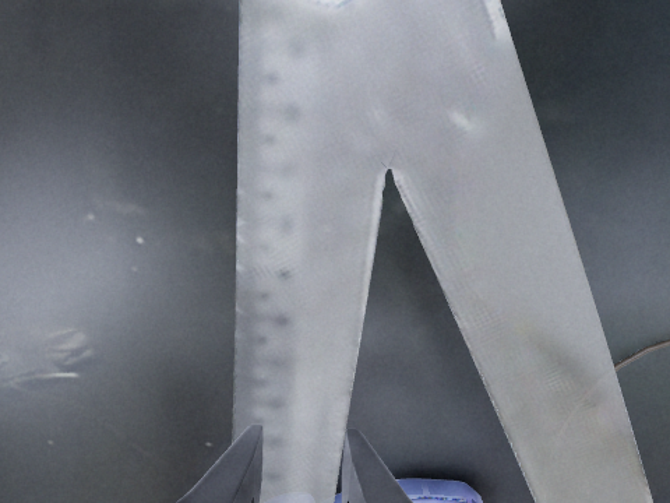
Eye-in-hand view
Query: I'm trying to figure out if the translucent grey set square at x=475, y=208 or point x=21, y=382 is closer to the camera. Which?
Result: The translucent grey set square at x=475, y=208
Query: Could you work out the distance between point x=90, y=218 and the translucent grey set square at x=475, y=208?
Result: 12.2 centimetres
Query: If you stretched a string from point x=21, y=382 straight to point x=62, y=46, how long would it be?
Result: 11.7 centimetres
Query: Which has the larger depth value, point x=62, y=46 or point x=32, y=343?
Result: Point x=32, y=343
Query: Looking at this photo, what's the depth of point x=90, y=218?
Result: 15.4 centimetres
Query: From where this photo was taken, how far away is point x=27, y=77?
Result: 13.9 centimetres
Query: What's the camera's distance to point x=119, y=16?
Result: 13.4 centimetres
